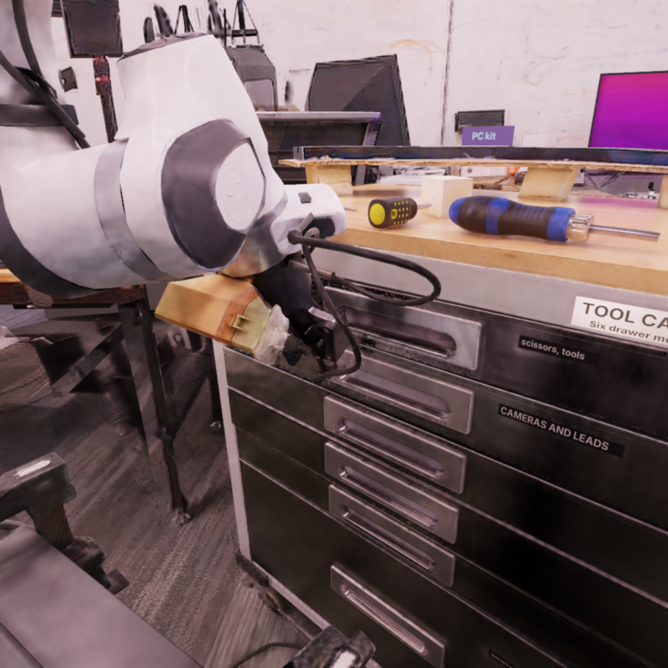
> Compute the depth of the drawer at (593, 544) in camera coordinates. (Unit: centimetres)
Approximately 43 cm
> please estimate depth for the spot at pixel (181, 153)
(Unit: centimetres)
Approximately 27 cm
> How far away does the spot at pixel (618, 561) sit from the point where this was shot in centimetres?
Approximately 42 cm
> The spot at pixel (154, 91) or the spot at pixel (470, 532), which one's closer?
The spot at pixel (154, 91)
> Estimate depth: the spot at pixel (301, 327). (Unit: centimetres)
Approximately 48 cm
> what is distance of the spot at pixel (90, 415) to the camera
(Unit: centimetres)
Approximately 177 cm
